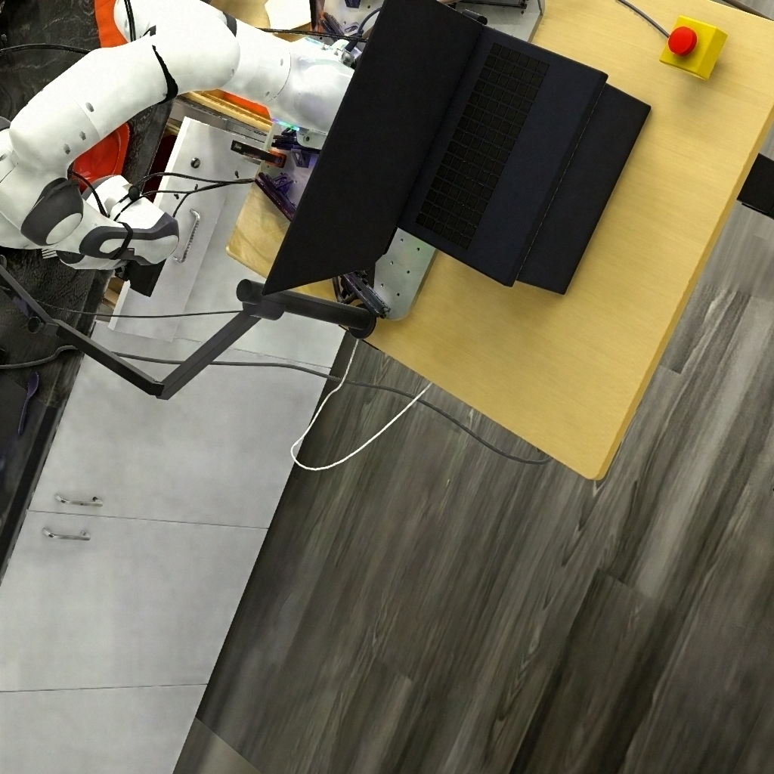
object width the emergency stop button: 0.07 meters.
